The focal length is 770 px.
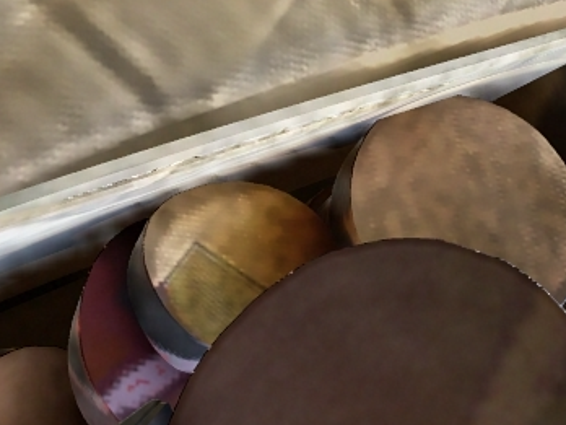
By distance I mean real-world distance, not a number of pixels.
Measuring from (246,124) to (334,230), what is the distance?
0.06 m

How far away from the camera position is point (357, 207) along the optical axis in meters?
0.20

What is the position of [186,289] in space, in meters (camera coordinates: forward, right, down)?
(0.193, -0.023, 0.018)

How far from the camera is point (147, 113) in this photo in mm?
162

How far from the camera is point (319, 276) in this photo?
124 millimetres

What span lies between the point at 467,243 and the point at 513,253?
1.4cm

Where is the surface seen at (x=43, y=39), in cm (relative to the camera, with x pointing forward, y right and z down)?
(15.7, -4.7, -3.4)

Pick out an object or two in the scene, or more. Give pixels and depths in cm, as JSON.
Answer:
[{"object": "wooden disc", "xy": [374, 412], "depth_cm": 11.6}]

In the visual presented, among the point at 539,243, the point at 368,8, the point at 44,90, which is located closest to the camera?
the point at 44,90

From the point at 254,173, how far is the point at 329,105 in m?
0.07

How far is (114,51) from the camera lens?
0.532 feet

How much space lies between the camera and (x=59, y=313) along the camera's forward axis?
31.8 cm

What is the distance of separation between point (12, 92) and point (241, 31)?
0.165ft

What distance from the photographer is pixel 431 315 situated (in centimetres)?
11.9

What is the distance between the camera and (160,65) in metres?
0.17

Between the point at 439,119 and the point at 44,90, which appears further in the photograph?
the point at 439,119

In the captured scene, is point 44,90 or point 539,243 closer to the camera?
point 44,90

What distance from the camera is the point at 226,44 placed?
17.2 centimetres
